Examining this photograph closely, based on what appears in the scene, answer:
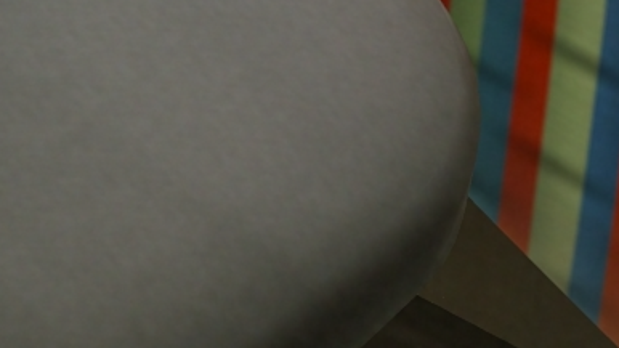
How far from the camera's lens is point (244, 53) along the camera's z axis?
1206 millimetres

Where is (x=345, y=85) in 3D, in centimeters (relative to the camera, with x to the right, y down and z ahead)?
(0.9, -2.2, 120.6)

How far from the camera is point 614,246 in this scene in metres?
1.480

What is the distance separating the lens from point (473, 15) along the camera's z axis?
1475 mm

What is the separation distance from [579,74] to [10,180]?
13.06 inches

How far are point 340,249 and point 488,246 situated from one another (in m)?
0.722

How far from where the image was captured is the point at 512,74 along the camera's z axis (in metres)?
1.475

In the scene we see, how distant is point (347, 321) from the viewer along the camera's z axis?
3.870 ft

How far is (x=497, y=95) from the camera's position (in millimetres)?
1484

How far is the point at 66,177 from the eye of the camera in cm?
116.6

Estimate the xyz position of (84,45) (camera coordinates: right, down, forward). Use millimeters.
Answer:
(-57, -32, 1200)

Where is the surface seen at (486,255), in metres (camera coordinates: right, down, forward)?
(0.071, 0.033, 1.897)

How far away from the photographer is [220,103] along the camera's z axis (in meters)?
1.192

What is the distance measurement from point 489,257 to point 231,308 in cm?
75.0

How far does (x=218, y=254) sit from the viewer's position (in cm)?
115.9

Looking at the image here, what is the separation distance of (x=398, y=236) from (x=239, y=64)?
0.060 m
